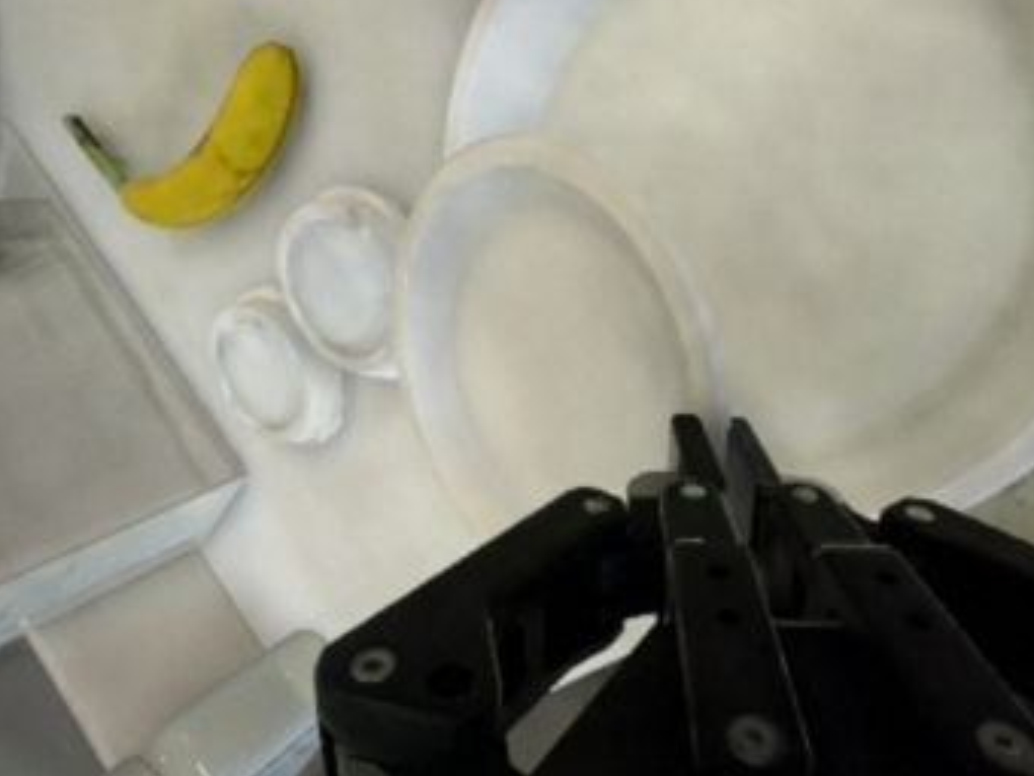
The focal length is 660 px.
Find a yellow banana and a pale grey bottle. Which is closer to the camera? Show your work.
Yellow banana: at (202, 193), depth ≈ 32.8 cm
Pale grey bottle: at (238, 710), depth ≈ 37.1 cm
Compare the depths: 32.8 < 37.1
Closer: yellow banana
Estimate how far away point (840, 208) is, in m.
0.202
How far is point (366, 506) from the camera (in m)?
0.367
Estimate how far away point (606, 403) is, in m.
0.198
